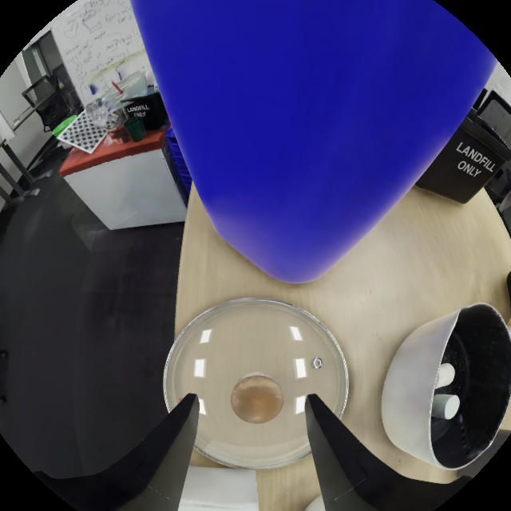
nearest to tool tip (the marshmallow at column 439, row 409 vs the surface at column 390, row 424) - the surface at column 390, row 424
gripper nearer the surface at column 241, row 414 vs the surface at column 424, row 387 - the surface at column 241, row 414
